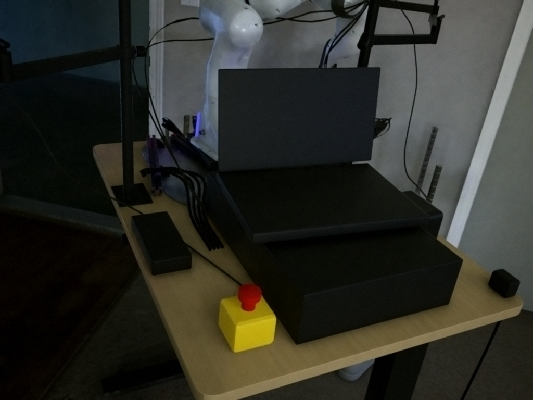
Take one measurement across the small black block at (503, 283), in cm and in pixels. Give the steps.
Real span ≈ 4.6 cm
Opposite edges: (497, 292), (511, 274)
Apparent span = √((511 - 497)² + (292 - 274)²) = 23 px
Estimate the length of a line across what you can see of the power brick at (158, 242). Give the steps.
Real span ≈ 8.4 cm
Opposite edges: (141, 250), (179, 234)
Apparent span = √((179 - 141)² + (250 - 234)²) = 41 px
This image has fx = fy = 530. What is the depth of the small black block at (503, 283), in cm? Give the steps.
Distance from the camera = focal length × real span / apparent span = 530 × 4.6 / 23 = 106.0 cm
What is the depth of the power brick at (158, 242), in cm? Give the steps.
Distance from the camera = focal length × real span / apparent span = 530 × 8.4 / 41 = 108.6 cm
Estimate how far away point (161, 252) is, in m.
1.025
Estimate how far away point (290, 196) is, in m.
1.063
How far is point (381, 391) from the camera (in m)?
1.120
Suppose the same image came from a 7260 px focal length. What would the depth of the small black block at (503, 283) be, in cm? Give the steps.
Distance from the camera = focal length × real span / apparent span = 7260 × 4.6 / 23 = 1452.0 cm
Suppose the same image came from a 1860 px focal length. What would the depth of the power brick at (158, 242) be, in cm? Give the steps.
Distance from the camera = focal length × real span / apparent span = 1860 × 8.4 / 41 = 381.1 cm
